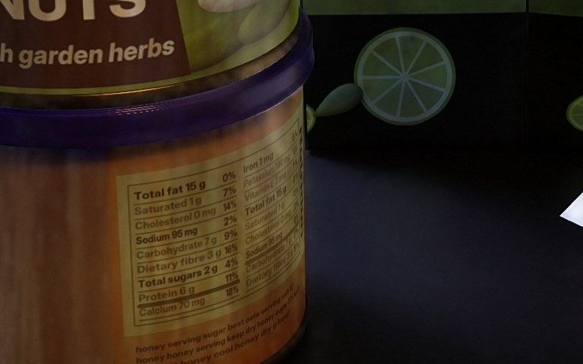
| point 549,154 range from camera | 54.4cm. |
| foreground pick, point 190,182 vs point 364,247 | Point 190,182. |
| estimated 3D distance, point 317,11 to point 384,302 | 9.0cm. |
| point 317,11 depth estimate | 53.2cm. |
